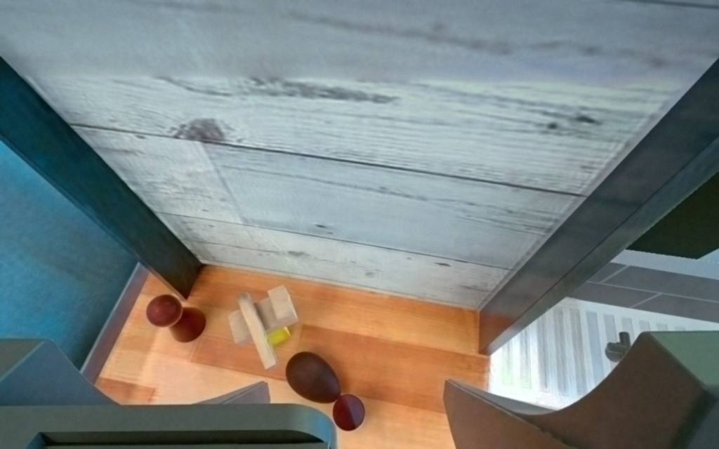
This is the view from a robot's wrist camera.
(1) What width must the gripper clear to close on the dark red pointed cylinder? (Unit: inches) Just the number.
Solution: 1.1
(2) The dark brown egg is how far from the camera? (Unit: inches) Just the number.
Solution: 13.4
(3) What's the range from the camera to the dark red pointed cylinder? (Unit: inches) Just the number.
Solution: 11.5
